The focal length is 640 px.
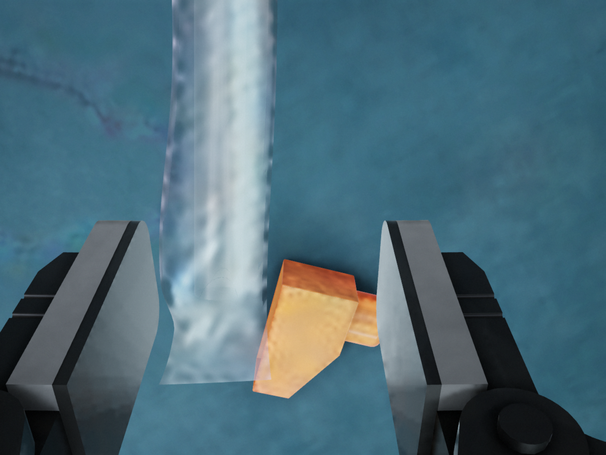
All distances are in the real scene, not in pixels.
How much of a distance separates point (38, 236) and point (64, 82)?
82 millimetres

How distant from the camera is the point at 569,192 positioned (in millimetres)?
320

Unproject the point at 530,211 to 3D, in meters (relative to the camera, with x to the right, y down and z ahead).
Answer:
(0.115, -0.008, 0.324)

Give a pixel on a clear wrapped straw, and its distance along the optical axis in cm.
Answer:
(238, 132), 13.6 cm

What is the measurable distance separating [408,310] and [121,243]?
0.042m

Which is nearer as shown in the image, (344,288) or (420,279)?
(420,279)

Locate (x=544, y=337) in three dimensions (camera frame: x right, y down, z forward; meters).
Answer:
(0.132, 0.060, 0.350)

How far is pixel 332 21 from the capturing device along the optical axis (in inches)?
11.45

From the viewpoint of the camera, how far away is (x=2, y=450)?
6.0 cm

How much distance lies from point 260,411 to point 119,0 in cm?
23.0

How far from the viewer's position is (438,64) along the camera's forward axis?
0.976ft

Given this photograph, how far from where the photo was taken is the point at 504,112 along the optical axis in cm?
30.6

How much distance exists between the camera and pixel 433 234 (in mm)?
94

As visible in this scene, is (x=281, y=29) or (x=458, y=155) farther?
(x=458, y=155)

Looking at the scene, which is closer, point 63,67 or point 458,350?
point 458,350

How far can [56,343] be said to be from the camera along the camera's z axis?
74mm

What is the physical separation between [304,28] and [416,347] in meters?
0.242

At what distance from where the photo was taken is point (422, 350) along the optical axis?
0.073m
